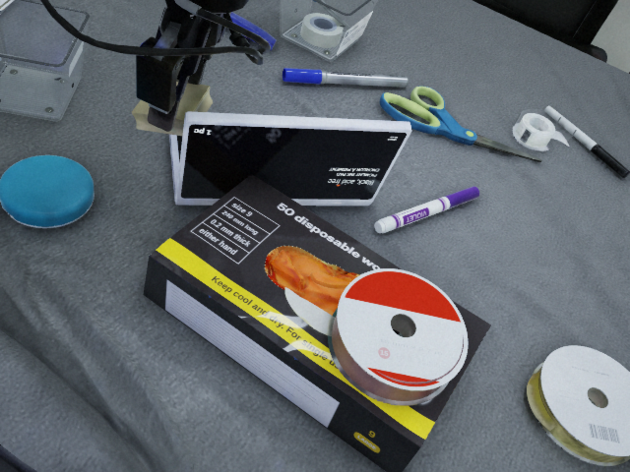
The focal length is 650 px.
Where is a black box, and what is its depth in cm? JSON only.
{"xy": [256, 275], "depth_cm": 49.7}
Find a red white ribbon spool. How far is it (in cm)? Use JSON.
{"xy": [441, 331], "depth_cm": 46.5}
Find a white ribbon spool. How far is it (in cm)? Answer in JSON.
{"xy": [567, 403], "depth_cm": 52.5}
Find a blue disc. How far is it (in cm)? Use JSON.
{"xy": [68, 194], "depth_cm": 56.2}
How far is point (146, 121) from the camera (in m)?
0.550
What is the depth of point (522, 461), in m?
0.505
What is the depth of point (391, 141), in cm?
56.3
